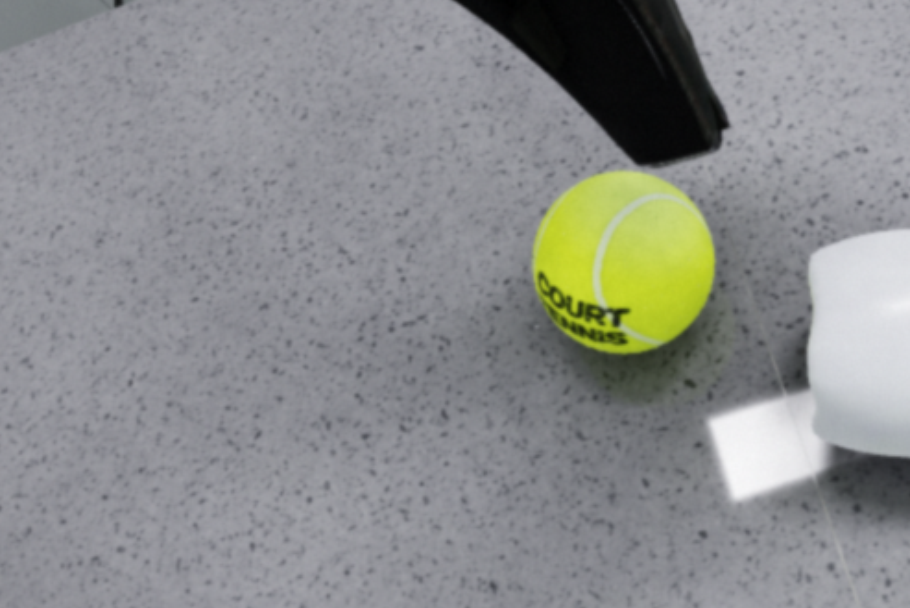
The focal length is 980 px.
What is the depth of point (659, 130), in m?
0.20
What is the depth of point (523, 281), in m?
0.41
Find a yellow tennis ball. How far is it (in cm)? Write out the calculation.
Pixel: (650, 283)
Edge pixels: (622, 171), (622, 352)
Span in the image = 352 - 171 = 181 px
True span: about 6.4 cm
Depth = focal length * true span / span in the image = 980 * 6.4 / 181 = 34.7 cm
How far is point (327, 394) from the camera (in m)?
0.41
